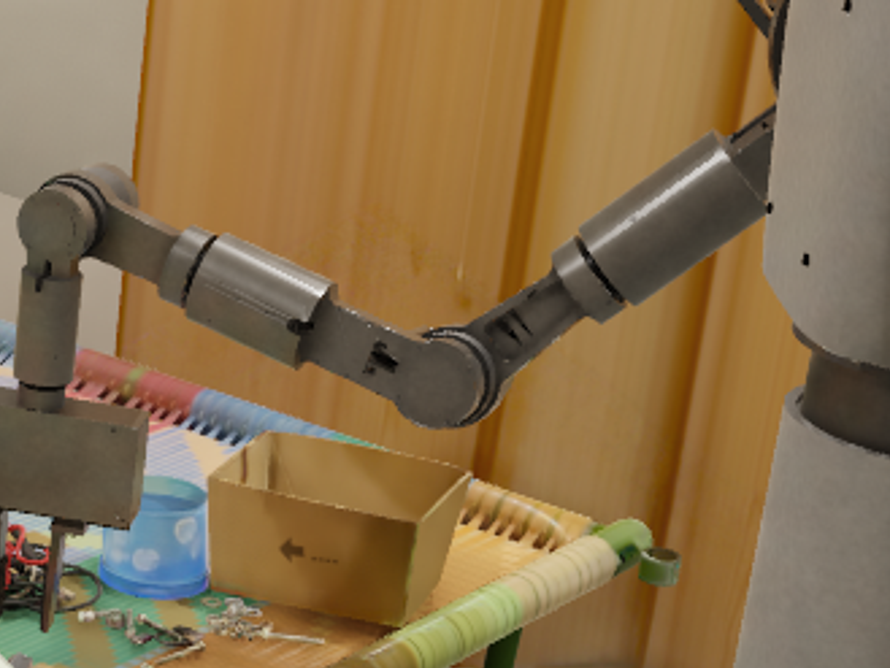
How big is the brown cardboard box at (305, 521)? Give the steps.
Physical size: about 21.7 cm
Edges: (208, 502), (448, 549)
Size in pixels = sqrt((448 - 208)^2 + (549 - 502)^2) = 245 px
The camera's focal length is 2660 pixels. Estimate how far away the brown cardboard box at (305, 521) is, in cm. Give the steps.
Distance = focal length * physical size / size in pixels = 2660 * 21.7 / 245 = 235.6 cm
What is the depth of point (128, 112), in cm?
385.3
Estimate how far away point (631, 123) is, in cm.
306.8
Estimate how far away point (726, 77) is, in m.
3.07
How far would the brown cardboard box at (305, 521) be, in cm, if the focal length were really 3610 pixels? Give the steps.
Distance = focal length * physical size / size in pixels = 3610 * 21.7 / 245 = 319.7 cm
